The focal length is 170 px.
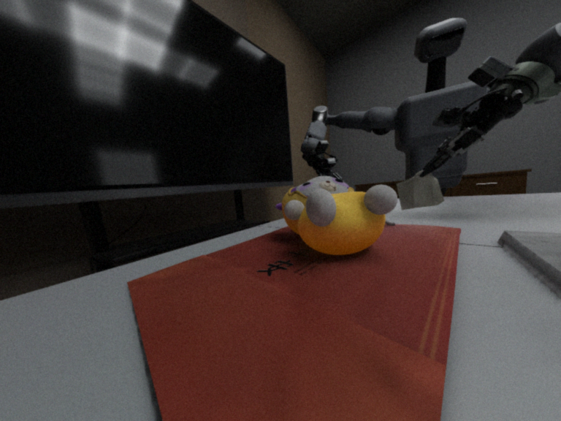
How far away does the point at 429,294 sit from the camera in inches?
5.18

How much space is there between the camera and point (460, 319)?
0.122 metres

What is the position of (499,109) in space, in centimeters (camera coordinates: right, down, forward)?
(45.6, -21.1, 35.7)

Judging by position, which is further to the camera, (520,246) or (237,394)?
(520,246)

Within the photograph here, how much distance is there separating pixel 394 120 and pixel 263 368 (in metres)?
1.100

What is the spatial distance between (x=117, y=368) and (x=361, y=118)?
1147mm

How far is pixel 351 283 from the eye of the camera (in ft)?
0.516

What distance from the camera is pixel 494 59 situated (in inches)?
13.88

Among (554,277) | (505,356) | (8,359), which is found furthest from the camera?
(554,277)

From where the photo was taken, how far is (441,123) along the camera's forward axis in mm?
408

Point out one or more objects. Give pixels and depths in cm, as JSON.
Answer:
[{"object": "flat cream rectangle", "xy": [425, 188], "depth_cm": 43.9}]

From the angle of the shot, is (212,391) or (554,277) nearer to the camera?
(212,391)

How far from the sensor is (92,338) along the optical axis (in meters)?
0.136

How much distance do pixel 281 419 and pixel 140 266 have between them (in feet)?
1.044

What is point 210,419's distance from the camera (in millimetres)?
72

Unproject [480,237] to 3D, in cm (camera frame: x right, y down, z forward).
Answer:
(31.9, 4.3, 27.3)

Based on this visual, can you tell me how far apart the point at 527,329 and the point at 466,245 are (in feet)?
0.585

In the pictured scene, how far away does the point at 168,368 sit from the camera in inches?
3.86
